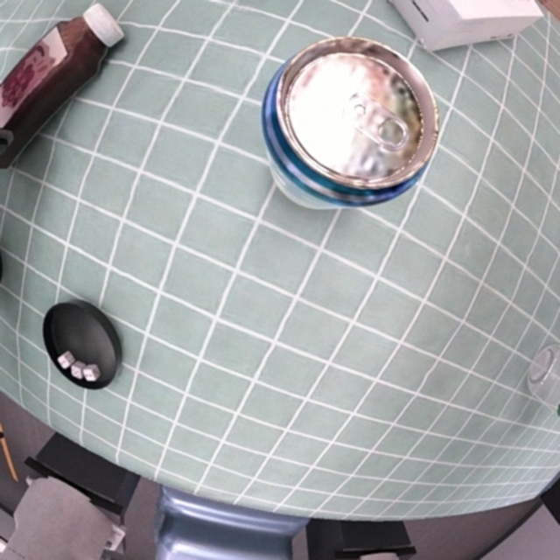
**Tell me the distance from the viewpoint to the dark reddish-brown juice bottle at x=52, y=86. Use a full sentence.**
The depth at the dark reddish-brown juice bottle at x=52, y=86 is 13.3 cm.

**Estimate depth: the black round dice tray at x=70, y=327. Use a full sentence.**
Along the camera's viewing axis, the black round dice tray at x=70, y=327 is 20.7 cm out.

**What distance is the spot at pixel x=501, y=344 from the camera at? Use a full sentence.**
The depth at the spot at pixel x=501, y=344 is 22.5 cm.

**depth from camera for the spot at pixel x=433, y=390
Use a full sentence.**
Measured from the camera, the spot at pixel x=433, y=390 is 23.3 cm away.

